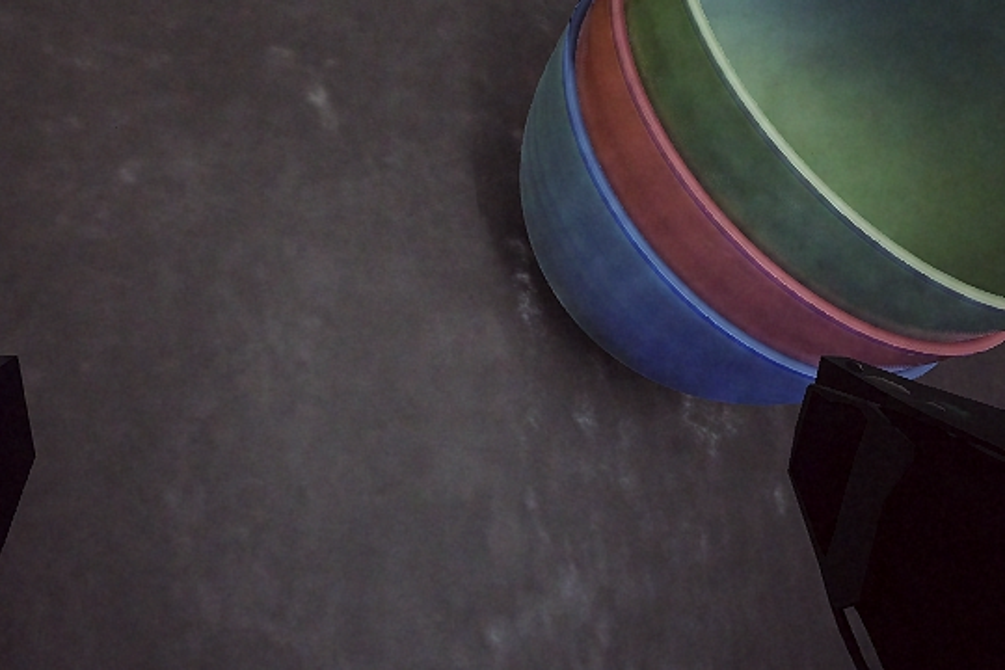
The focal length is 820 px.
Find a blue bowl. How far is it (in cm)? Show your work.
Location: (661, 343)
Endpoints: (536, 88), (731, 403)
Span in pixels = √((731 - 536)² + (403 - 88)²) = 370 px
Actual span ≈ 10.5 cm
Distance from the camera = focal length × actual span / span in pixels = 820 × 10.5 / 370 = 23.3 cm
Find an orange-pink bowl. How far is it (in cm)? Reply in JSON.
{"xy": [641, 177], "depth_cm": 19.4}
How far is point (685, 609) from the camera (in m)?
0.249
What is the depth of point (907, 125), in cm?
26.7
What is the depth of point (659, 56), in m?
0.183
